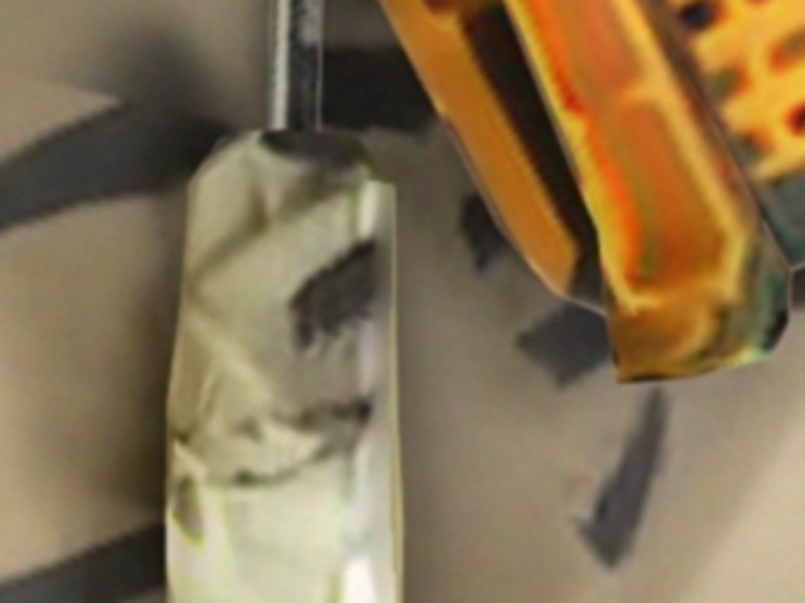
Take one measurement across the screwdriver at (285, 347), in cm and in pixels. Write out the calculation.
Real size ~ 2.7 cm
Endpoints: (174, 347), (395, 347)
Size in the image = 395 - 174 = 221 px
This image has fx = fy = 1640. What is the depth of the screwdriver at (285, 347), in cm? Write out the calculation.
Depth = focal length * real size / size in the image = 1640 * 2.7 / 221 = 20.0 cm
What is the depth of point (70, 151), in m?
0.215
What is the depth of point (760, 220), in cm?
15.8
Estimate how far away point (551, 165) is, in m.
0.167
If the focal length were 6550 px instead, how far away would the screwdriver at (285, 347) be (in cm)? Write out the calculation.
Depth = focal length * real size / size in the image = 6550 * 2.7 / 221 = 80.0 cm
